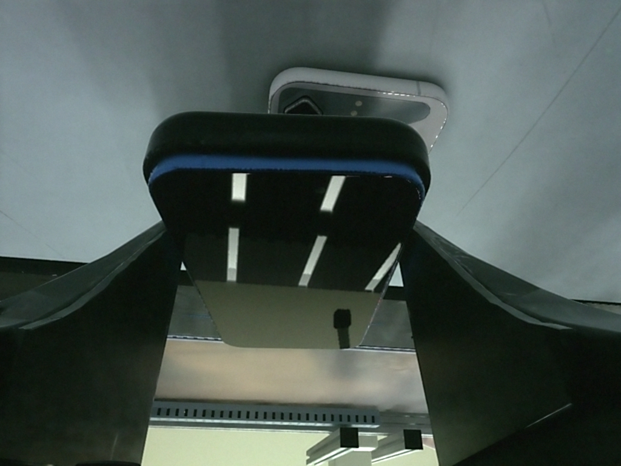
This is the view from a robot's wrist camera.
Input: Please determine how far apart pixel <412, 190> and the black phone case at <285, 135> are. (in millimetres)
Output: 34 millimetres
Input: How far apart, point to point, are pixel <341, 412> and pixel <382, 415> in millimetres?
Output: 100 millimetres
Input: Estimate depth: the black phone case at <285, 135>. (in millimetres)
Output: 104 millimetres
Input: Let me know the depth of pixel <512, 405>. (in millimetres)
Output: 77 millimetres
